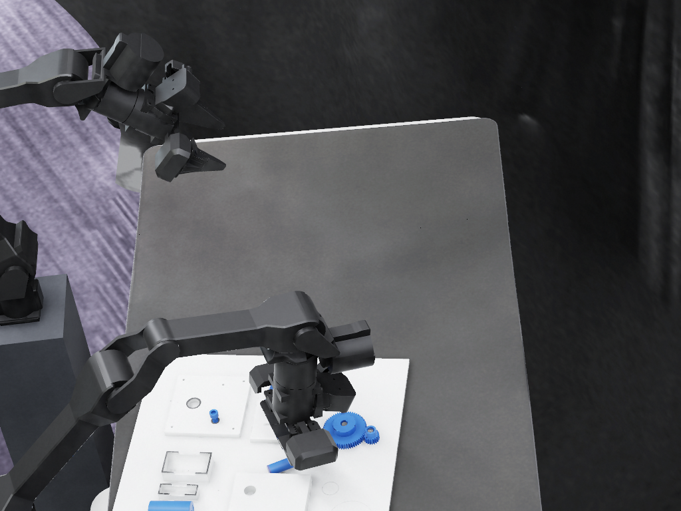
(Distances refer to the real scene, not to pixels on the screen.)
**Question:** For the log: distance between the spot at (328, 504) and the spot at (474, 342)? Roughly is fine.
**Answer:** 0.4 m.

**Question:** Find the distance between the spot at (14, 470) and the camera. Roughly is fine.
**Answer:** 2.4 m.

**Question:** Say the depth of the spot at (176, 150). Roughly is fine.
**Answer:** 2.6 m.

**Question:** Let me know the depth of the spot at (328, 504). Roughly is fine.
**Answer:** 2.6 m.

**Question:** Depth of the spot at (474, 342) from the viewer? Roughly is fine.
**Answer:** 2.8 m.

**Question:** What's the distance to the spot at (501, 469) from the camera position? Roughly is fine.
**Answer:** 2.6 m.

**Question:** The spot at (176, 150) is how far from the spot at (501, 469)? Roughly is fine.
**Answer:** 0.6 m.

